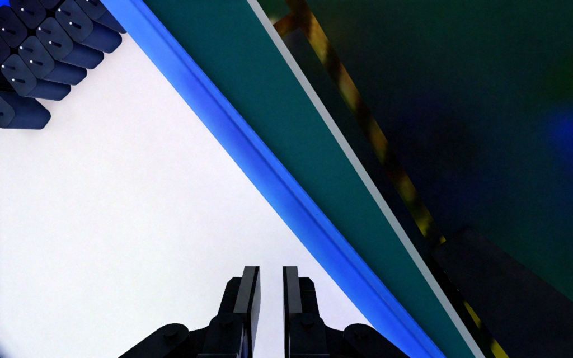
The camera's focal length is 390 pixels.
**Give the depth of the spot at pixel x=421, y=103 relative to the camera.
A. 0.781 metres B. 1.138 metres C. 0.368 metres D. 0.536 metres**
B

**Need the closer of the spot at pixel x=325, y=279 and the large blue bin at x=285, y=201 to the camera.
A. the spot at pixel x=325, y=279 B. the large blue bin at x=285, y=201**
B

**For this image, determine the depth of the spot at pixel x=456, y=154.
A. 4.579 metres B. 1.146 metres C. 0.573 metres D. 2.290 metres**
B

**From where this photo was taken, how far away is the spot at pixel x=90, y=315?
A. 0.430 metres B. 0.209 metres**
A

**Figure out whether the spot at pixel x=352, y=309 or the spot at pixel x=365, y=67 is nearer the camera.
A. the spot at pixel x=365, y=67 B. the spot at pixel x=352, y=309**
B

